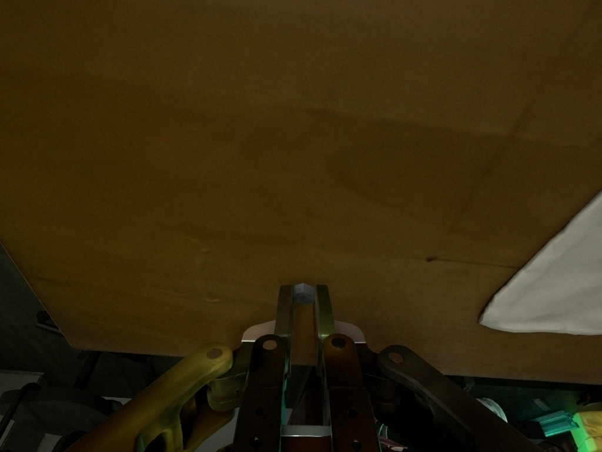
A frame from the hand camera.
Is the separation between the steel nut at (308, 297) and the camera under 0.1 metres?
no

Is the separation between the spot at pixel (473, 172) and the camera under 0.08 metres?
no

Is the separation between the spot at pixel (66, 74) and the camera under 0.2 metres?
yes

